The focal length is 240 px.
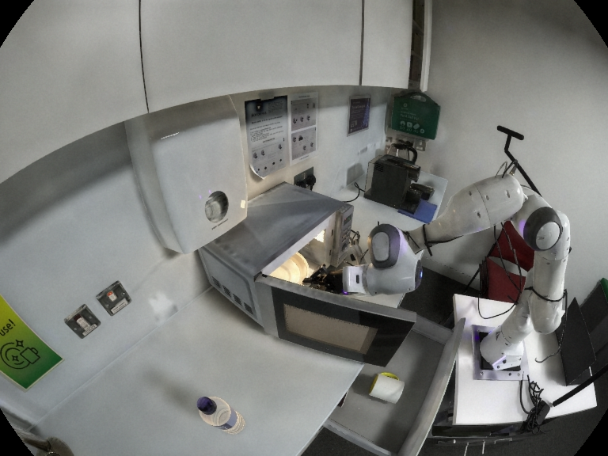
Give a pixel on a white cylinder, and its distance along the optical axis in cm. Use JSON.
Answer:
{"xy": [387, 384], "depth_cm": 63.7}

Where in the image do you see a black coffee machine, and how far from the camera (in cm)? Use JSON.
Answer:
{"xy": [385, 177], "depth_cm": 122.5}

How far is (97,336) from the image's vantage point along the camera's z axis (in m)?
0.471

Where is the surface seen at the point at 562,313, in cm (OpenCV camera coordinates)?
(141.6, 46.6, 72.7)

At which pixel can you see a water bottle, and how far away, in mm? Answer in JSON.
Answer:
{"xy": [223, 411], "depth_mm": 343}

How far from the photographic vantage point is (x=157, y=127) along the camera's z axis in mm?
382

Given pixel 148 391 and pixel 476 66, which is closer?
pixel 148 391

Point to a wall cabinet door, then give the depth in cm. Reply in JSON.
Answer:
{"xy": [397, 18], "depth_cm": 65.7}

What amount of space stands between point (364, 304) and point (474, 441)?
1123mm

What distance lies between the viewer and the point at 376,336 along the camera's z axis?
49.8cm

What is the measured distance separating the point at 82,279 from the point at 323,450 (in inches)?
54.84

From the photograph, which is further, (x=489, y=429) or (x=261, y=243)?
(x=489, y=429)

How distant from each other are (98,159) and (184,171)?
21.3 cm

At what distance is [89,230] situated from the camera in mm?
410

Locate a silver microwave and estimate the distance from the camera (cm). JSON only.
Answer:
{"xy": [300, 225], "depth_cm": 70.6}

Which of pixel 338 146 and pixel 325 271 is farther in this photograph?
pixel 338 146

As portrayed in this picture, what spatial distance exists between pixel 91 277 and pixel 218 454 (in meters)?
0.531

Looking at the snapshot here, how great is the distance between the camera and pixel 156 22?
0.579 feet

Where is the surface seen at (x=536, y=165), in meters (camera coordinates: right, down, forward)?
(1.657, -0.449, 1.131)

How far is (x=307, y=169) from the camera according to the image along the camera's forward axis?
3.505 ft

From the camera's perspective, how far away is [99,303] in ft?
1.530

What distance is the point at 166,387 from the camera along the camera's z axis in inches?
19.82

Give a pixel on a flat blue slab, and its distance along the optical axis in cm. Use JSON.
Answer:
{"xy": [428, 212], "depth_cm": 124.8}
